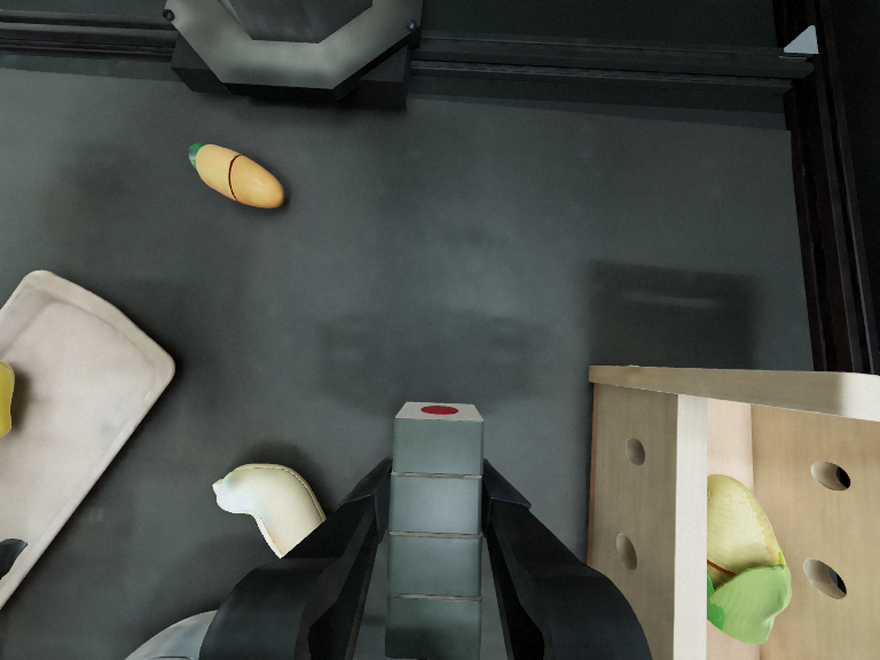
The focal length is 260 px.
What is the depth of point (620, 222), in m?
0.209
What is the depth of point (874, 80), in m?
0.192
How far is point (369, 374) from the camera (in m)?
0.196
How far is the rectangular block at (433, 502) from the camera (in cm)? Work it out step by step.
Physical span ≈ 3.6 cm
Endpoints: (389, 501), (481, 505)
Span in pixels = √((481 − 389)² + (505 − 501)²) = 92 px
Depth = focal length × physical span ÷ span in pixels = 260 × 3.6 ÷ 92 = 10.2 cm
